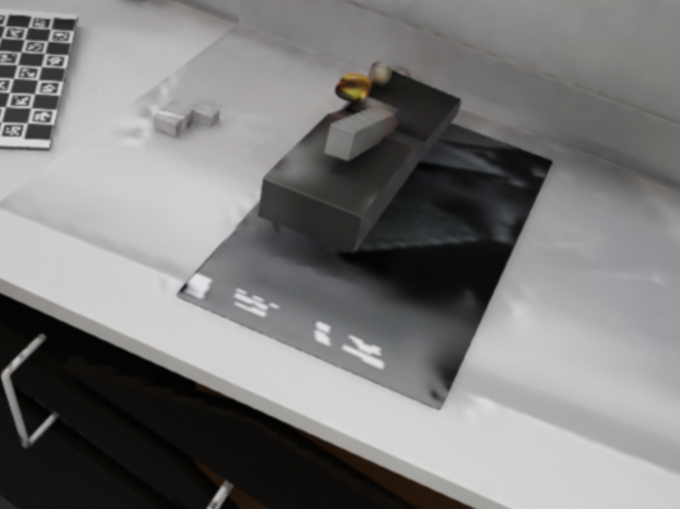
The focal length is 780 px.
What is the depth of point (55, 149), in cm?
98.4
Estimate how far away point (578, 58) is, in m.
1.13
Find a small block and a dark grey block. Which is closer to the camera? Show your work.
Small block: at (183, 114), depth ~ 104.5 cm
Dark grey block: at (329, 162), depth ~ 86.4 cm
Comparison: 86.4 < 104.5
Answer: dark grey block
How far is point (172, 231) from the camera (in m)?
0.92
